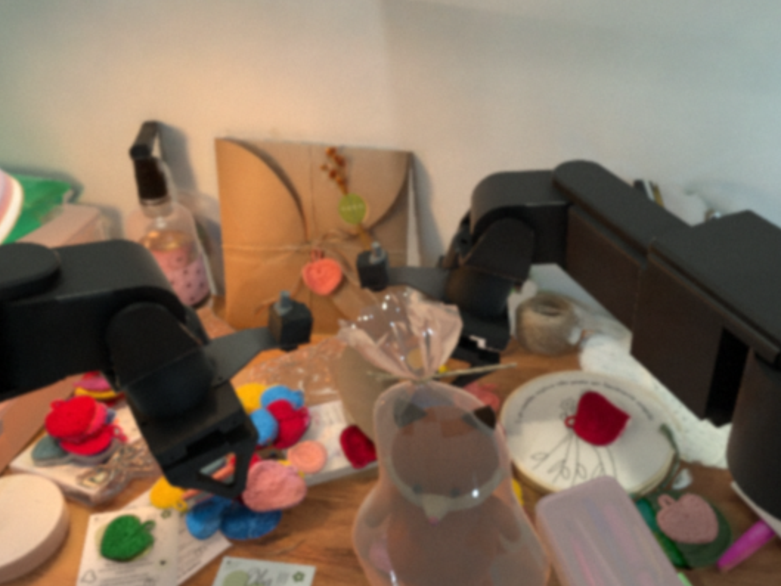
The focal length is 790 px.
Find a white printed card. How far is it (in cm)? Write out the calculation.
Position in the image: (160, 583)
Endpoints: (81, 563), (176, 566)
Size in the image = √((176 − 81)² + (566 − 563)²) = 95 px
Real size ≈ 7.8 cm
Depth = focal length × real size ÷ size in the image = 790 × 7.8 ÷ 95 = 64.9 cm
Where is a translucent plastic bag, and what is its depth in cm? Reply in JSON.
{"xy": [440, 504], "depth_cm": 47.2}
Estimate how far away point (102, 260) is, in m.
0.472
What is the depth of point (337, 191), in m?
0.805
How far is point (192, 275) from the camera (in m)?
0.854
